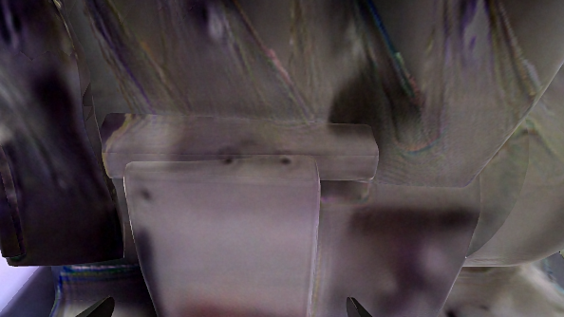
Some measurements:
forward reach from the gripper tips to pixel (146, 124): 1.1 centimeters
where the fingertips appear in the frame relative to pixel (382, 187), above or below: below
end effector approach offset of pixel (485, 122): 1.0 centimeters
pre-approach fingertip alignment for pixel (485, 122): right 9.1 centimeters / up 6.1 centimeters
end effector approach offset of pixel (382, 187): 2.4 centimeters
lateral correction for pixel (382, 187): right
